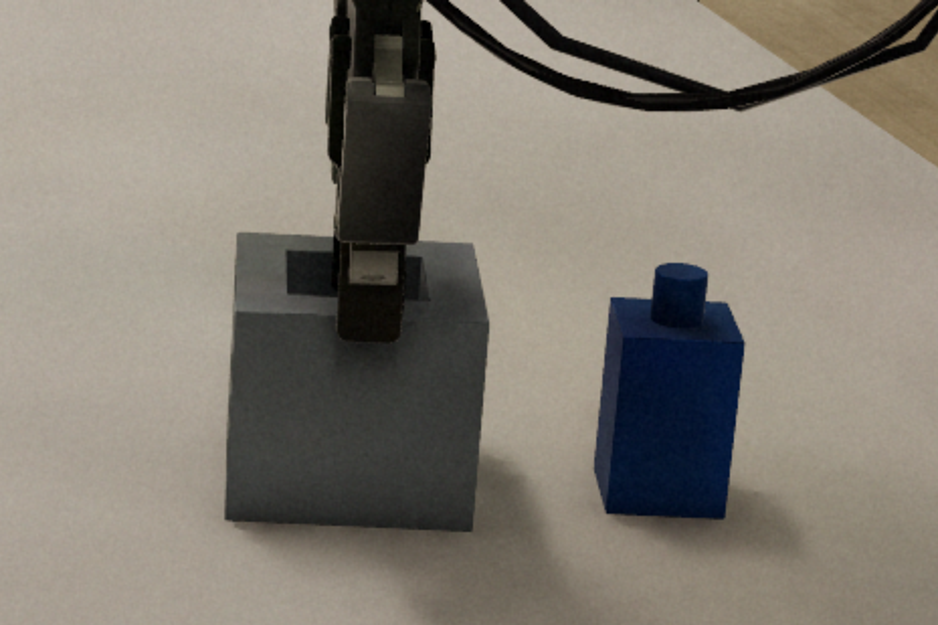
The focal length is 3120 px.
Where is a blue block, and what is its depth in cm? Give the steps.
Location: (645, 371)
Opposite edges: (658, 515), (683, 263)
Apparent size = √((683 - 658)² + (515 - 263)²) = 253 px
Physical size ≈ 9.3 cm
Distance = focal length × physical size / apparent size = 3120 × 9.3 / 253 = 114.7 cm
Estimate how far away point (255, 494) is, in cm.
112.2
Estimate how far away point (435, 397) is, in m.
1.109
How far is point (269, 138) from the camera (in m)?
1.583
